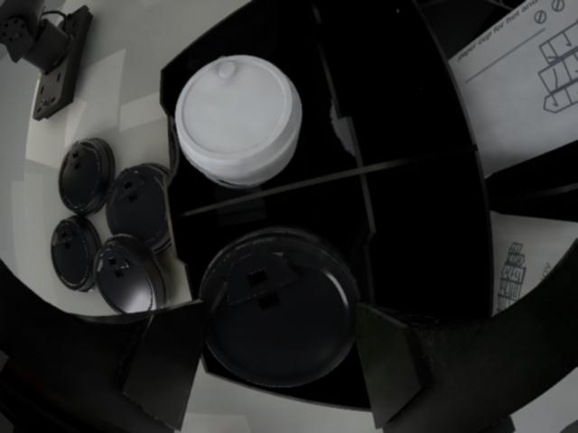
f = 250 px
[request] Report the depth value at the black lid at pixel (268, 291).
[reply] about 115 mm
[request] Report the depth difference of the point at (489, 270) with respect to the point at (46, 358).
[reply] about 58 mm
[request] Relative to the camera, is the point at (97, 323) nearer than the point at (287, 295)?
[reply] yes
[request] i need the depth for the point at (282, 108)
[reply] about 148 mm
[request] depth of the point at (325, 285)
[reply] about 116 mm
